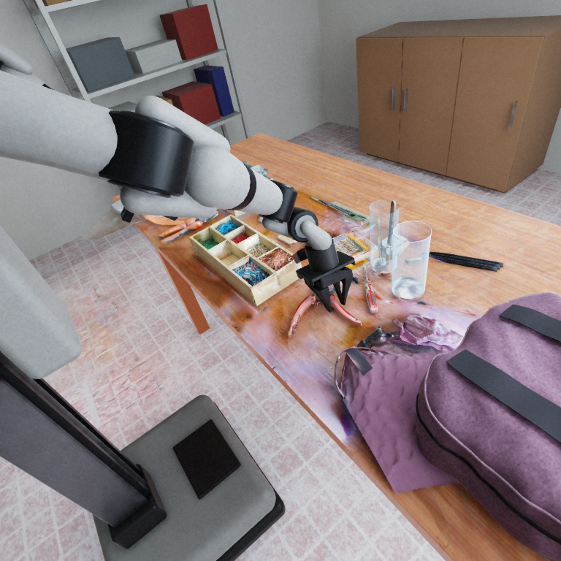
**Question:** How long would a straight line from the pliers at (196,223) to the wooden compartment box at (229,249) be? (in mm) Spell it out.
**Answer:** Two hundred twelve millimetres.

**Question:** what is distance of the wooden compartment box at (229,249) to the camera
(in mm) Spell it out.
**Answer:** Nine hundred thirty-eight millimetres.

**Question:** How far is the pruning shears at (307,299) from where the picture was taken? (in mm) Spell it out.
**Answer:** Seven hundred seventy-one millimetres.

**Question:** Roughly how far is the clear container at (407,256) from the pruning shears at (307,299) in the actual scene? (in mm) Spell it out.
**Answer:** Two hundred twenty-four millimetres.

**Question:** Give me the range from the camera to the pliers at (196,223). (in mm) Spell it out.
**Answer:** One thousand eighty-six millimetres.

